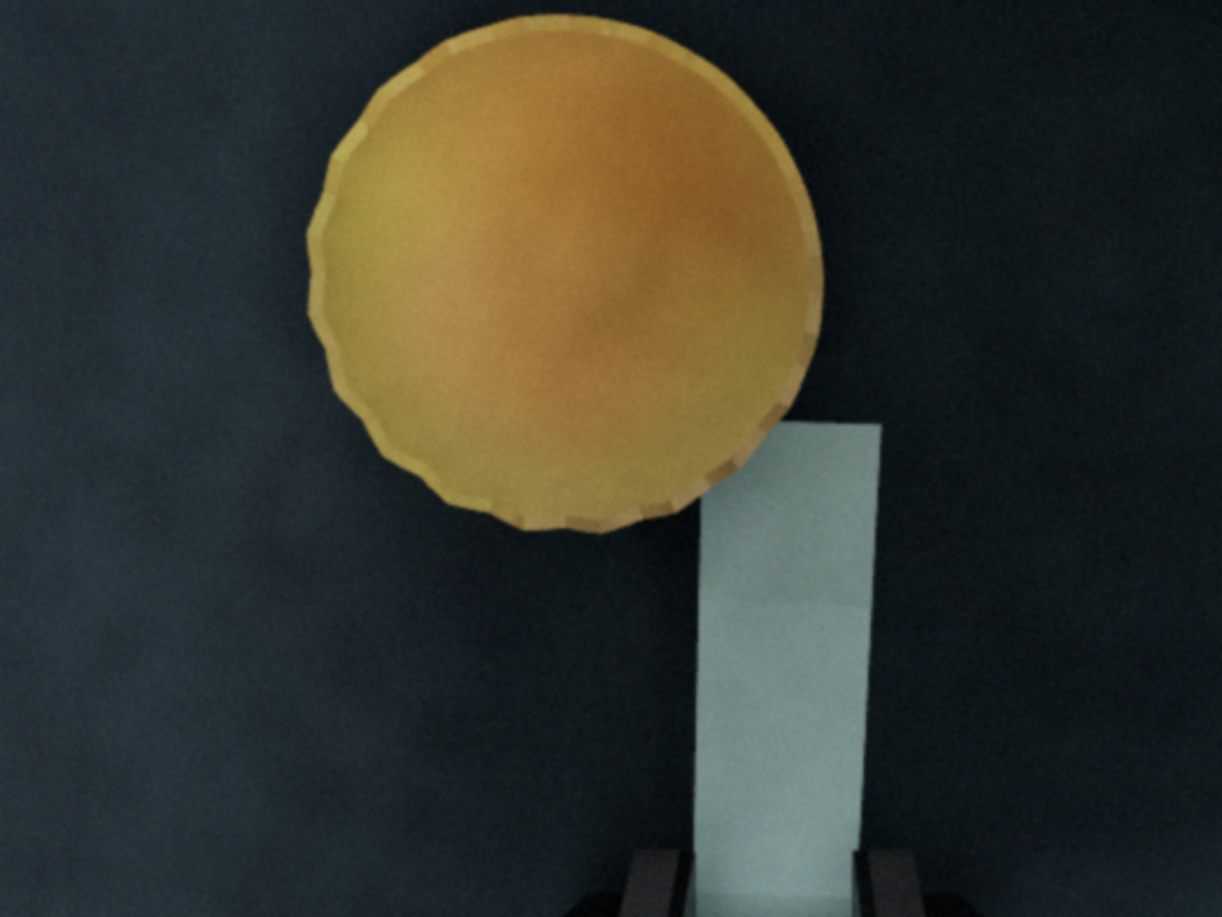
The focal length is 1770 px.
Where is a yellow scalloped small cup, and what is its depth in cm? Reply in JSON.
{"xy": [636, 247], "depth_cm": 18.3}
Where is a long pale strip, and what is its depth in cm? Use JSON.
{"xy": [771, 510], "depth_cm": 18.7}
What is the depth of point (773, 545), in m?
0.19
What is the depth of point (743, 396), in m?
0.17
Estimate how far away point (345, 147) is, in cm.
15.8
